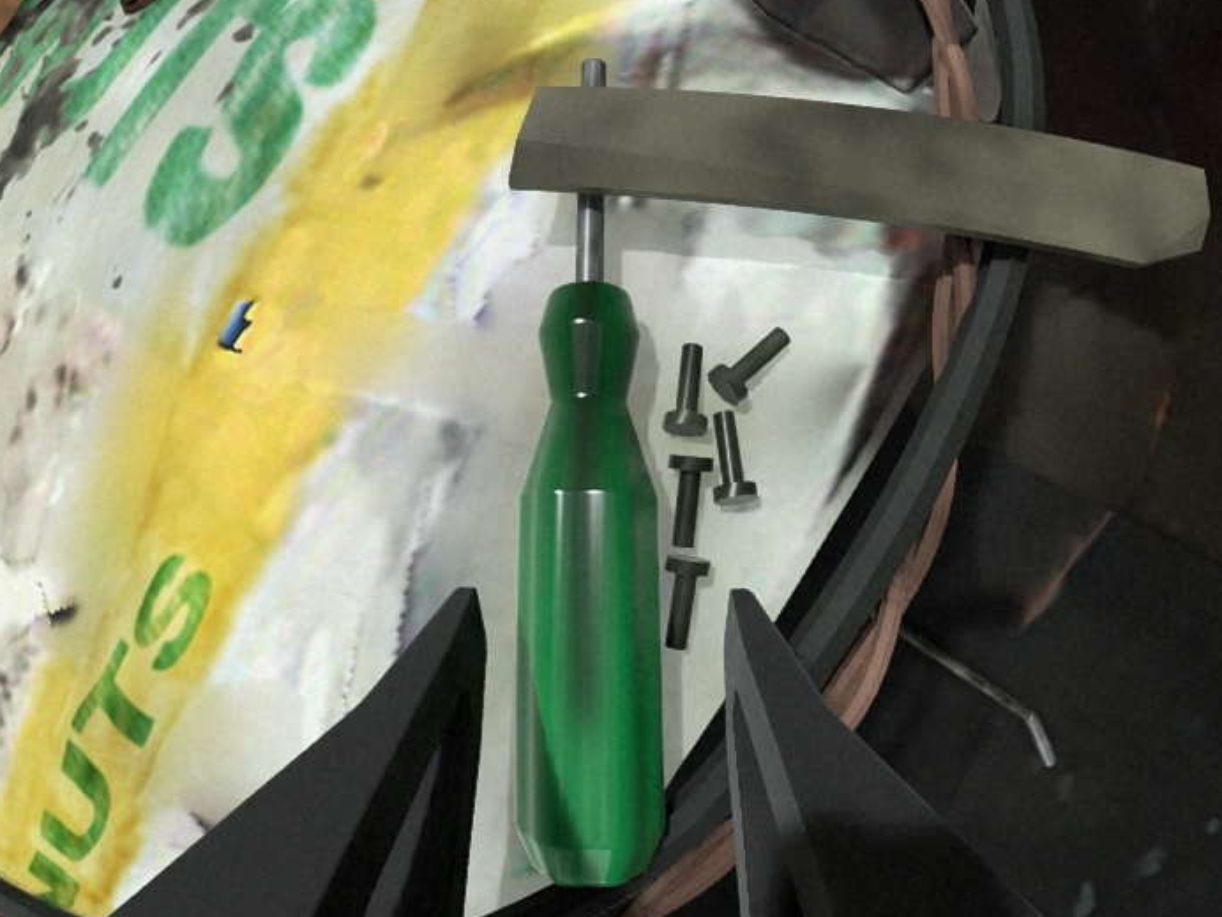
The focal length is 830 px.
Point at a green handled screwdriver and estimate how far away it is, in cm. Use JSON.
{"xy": [610, 801], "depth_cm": 12.1}
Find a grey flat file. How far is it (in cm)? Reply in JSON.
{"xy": [760, 156], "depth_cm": 13.2}
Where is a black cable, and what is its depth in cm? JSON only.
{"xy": [813, 640], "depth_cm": 13.8}
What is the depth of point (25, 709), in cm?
14.4
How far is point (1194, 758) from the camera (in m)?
0.480
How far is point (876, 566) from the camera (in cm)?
13.8
